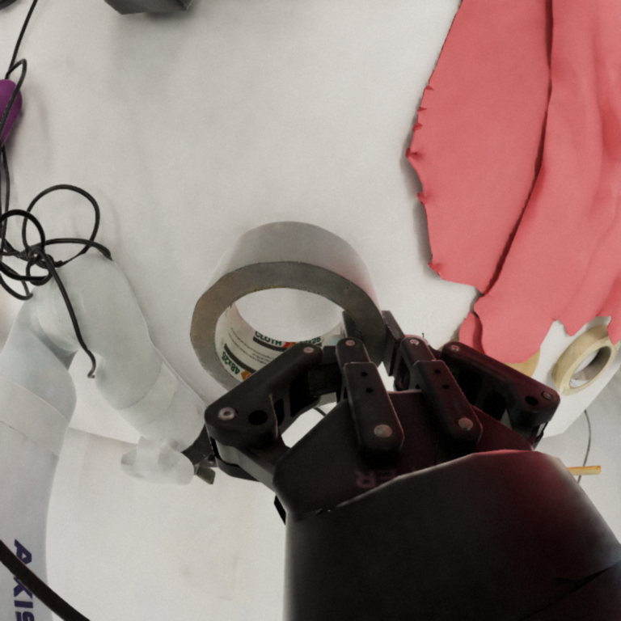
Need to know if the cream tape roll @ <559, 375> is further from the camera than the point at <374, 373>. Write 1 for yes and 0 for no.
1

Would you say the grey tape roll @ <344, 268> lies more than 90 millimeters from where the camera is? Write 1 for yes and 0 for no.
1

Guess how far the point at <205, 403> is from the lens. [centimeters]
33.0 centimeters

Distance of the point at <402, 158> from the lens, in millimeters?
175 millimeters

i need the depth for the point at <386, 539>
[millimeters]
36 millimeters

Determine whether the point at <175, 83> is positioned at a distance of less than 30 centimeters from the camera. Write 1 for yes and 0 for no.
1

